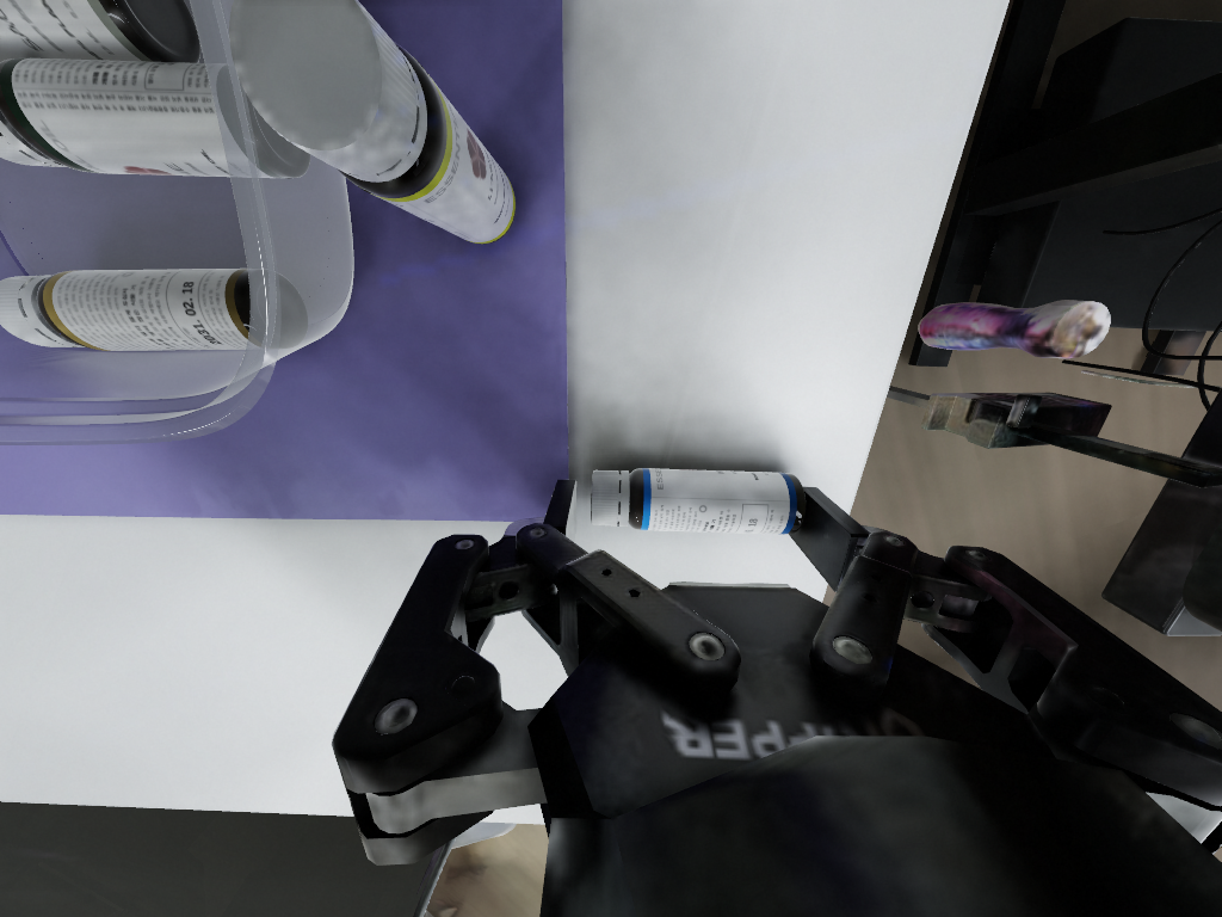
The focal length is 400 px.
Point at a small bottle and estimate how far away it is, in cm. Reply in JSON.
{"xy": [715, 500], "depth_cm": 14.2}
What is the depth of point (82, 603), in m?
0.187
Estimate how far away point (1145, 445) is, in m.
0.944
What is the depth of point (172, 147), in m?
0.104
